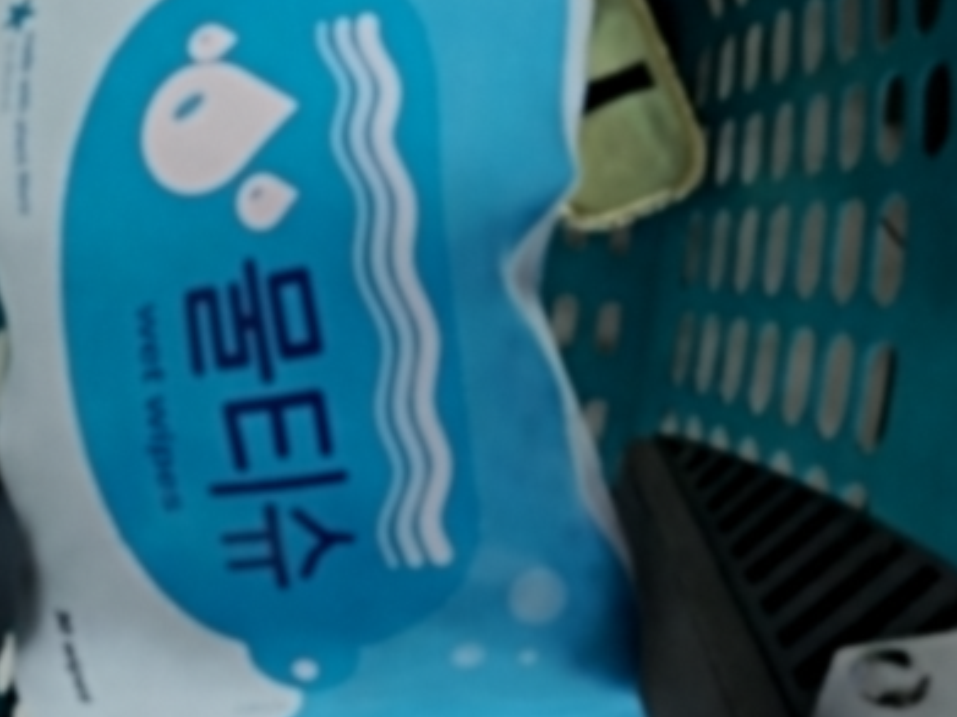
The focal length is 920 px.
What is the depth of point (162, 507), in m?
0.090
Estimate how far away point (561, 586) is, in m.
0.094
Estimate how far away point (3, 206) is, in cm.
9.8
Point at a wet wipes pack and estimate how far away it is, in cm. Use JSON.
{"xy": [199, 130], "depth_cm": 9.1}
